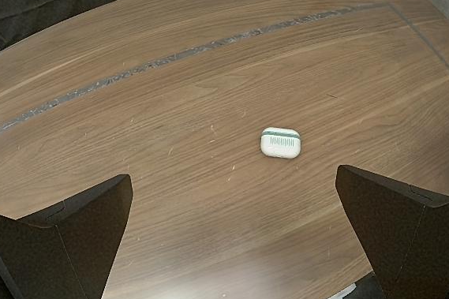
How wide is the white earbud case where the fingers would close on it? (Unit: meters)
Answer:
roughly 0.059 m
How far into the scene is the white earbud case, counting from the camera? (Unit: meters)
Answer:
roughly 0.397 m
